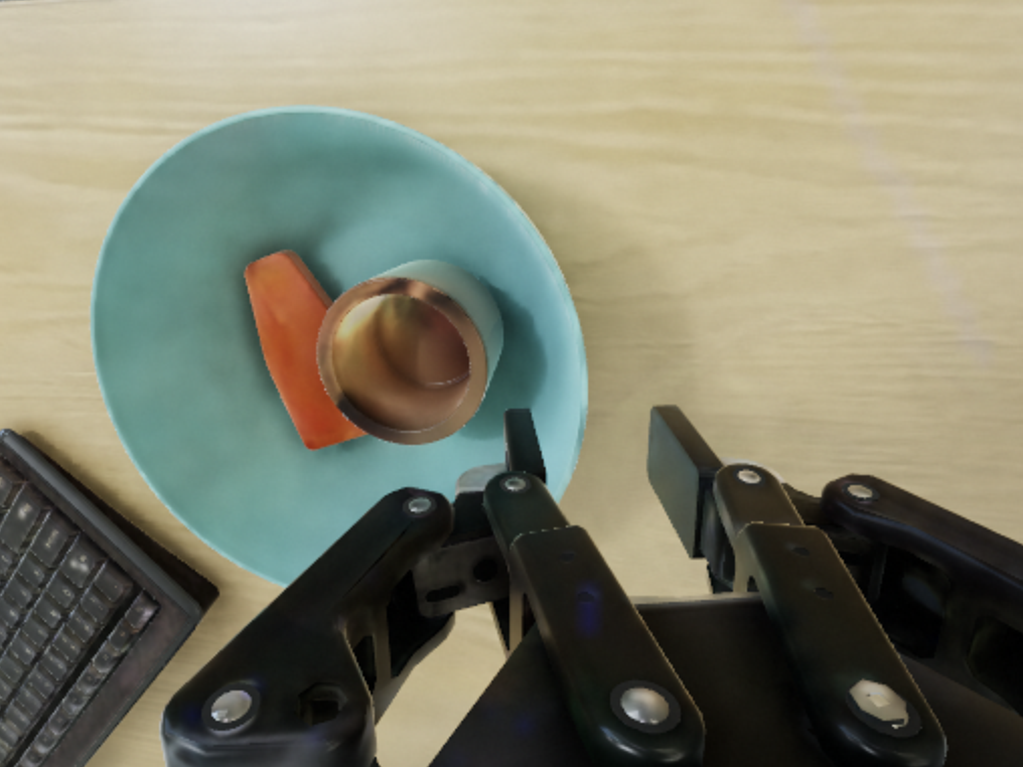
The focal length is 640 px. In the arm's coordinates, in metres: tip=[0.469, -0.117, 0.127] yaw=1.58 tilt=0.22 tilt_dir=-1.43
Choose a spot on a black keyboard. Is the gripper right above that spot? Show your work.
Black keyboard: pixel (39, 657)
Spot straight below the gripper: (597, 332)
Error right in the picture: about -0.294 m
Error up in the picture: about -0.190 m
Picture right, in the arm's axes = (cos(yaw), sin(yaw)) = (cos(1.58), sin(1.58)) = (-0.009, 1.000)
Picture up, in the arm's axes = (-sin(yaw), cos(yaw)) = (-1.000, -0.009)
Move = error right * picture right + error up * picture up = -0.294 * (-0.009, 1.000) + (-0.190) * (-1.000, -0.009) = (0.193, -0.292) m
Target = tip + move = (0.469, -0.117) + (0.193, -0.292) = (0.662, -0.409) m
Length of the move = sqrt(0.193^2 + (-0.292)^2) = 0.350 m
Lined up (within 0.02 m)? 0.350 >= 0.02, so no
